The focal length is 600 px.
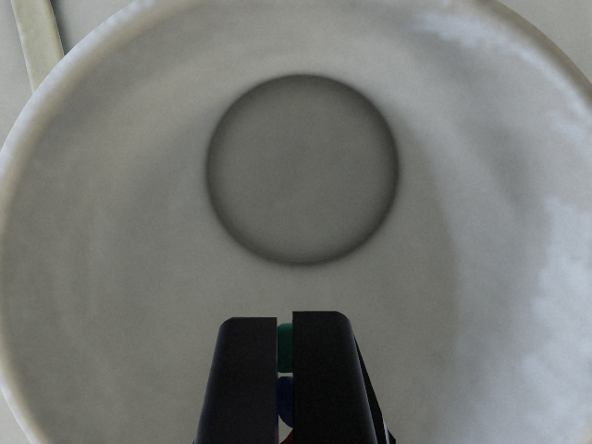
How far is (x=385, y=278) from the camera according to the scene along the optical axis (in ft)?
0.53

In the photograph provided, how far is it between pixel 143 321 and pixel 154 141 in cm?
3.6

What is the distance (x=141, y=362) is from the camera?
111 millimetres

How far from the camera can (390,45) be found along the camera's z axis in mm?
100

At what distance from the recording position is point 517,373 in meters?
0.10

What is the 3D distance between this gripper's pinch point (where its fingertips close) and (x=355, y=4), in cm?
4.9

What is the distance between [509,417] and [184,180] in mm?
98

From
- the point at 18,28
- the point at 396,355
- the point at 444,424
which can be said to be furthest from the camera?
the point at 18,28

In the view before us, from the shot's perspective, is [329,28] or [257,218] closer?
[329,28]

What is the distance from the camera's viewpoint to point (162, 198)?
0.464ft

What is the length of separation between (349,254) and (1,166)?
125 millimetres

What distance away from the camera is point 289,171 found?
18.0 centimetres

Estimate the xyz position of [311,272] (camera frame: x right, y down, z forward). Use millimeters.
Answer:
(5, 15, 183)

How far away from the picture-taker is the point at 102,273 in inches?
4.27

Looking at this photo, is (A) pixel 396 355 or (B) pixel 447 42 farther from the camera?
(A) pixel 396 355

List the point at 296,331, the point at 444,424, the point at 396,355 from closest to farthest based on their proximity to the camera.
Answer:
the point at 296,331 → the point at 444,424 → the point at 396,355

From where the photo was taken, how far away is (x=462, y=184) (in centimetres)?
13.0

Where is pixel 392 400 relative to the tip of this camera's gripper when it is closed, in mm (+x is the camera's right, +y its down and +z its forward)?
(20, 15, 48)

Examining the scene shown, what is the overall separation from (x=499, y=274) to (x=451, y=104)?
1.30 inches

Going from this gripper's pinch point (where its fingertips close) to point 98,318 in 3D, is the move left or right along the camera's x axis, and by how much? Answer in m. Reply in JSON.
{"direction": "left", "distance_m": 0.034}

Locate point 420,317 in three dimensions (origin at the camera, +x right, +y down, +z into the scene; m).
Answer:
(0.028, 0.021, 0.135)

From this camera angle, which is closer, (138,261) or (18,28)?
(138,261)

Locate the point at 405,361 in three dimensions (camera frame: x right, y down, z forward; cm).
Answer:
(2.3, 2.9, 12.8)

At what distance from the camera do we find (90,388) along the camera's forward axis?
95mm

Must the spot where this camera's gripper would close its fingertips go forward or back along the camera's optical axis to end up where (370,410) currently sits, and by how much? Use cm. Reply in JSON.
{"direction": "back", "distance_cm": 2.0}

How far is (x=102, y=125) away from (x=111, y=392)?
0.143ft

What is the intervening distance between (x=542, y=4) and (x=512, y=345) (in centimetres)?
11.7
